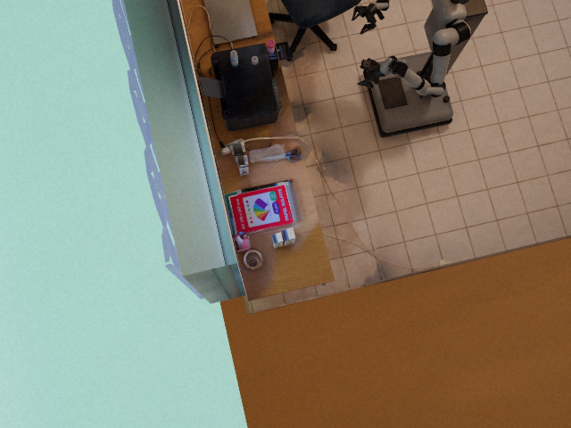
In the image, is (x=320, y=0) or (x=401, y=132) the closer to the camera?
(x=320, y=0)

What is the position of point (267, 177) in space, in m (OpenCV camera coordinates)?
(-0.096, -0.190, 3.562)

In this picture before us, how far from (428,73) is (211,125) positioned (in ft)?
4.68

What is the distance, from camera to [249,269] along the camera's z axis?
346.0cm

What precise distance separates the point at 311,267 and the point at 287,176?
1.641 ft

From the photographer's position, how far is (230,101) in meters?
3.45

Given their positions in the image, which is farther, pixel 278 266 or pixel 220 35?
pixel 220 35

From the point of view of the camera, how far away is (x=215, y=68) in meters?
3.53

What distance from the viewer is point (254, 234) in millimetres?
3498

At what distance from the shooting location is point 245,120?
3.50 m

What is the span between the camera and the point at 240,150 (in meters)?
3.52

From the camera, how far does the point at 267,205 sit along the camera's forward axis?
3516 millimetres

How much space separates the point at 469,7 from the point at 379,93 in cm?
106.9

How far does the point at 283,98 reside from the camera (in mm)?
3656

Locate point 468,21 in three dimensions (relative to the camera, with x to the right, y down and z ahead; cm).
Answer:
(92.6, -97.1, 342.8)

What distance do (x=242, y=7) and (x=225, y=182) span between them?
991 millimetres

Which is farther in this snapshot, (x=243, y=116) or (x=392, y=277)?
(x=392, y=277)
